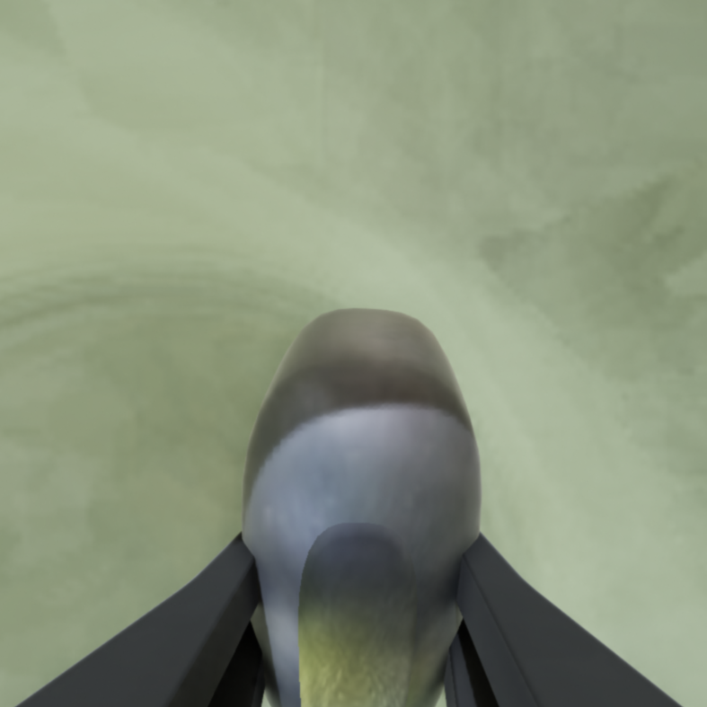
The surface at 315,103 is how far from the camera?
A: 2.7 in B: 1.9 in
A

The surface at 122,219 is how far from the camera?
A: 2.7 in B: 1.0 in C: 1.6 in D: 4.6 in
D

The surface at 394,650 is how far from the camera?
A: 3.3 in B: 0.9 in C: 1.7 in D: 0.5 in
A

